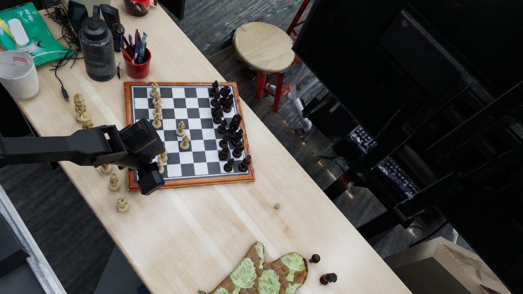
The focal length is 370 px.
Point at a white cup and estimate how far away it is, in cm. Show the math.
Pixel: (16, 70)
Edges: (19, 49), (19, 98)
Apparent size = 98 - 49 = 49 px
True size: about 14.4 cm
Depth = focal length * true size / apparent size = 370 * 14.4 / 49 = 108.7 cm
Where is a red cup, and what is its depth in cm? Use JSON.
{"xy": [137, 69], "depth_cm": 118.3}
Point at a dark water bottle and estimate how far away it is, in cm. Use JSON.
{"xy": [101, 72], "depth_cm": 114.3}
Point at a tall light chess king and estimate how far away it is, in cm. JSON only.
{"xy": [77, 100], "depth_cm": 102.6}
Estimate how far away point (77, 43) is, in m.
1.209
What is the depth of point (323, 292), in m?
1.073
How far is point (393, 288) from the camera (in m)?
1.137
